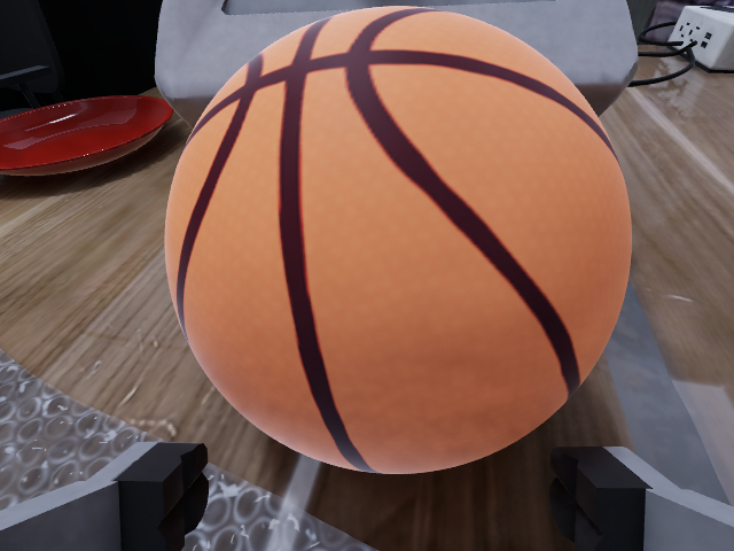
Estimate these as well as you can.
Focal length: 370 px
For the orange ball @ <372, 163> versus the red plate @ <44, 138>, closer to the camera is the orange ball.
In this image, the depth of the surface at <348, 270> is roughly 0.052 metres.
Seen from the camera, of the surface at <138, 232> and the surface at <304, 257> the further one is the surface at <138, 232>.
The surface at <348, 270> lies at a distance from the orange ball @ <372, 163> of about 0.015 metres.
